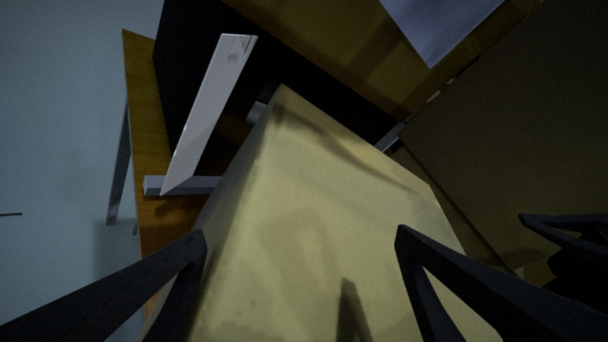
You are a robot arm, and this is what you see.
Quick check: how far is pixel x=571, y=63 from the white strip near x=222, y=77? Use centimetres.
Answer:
39.2cm
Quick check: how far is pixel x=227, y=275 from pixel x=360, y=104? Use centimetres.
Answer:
104.2cm
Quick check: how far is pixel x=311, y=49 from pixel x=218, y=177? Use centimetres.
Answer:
27.6cm
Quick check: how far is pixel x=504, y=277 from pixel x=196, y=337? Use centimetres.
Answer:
9.5cm
